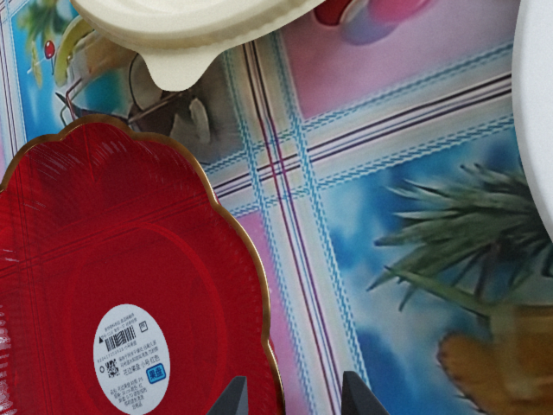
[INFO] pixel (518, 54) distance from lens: 7 cm
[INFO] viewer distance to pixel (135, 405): 17 cm
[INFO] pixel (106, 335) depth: 18 cm
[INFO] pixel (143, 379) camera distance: 17 cm
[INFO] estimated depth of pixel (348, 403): 9 cm
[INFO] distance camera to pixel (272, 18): 9 cm
